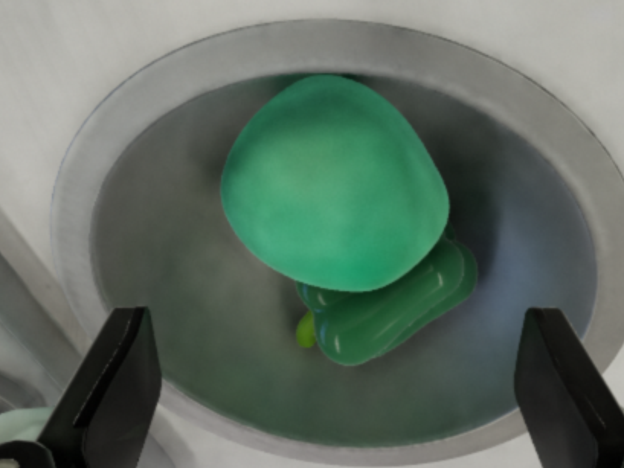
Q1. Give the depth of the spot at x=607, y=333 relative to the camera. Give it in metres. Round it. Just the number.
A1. 0.18

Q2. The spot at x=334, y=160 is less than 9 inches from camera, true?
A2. yep

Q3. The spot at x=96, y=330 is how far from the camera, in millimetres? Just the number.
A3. 203

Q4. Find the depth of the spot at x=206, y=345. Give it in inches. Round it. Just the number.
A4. 9

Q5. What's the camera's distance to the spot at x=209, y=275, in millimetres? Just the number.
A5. 238

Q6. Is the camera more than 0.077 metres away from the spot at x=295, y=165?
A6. yep

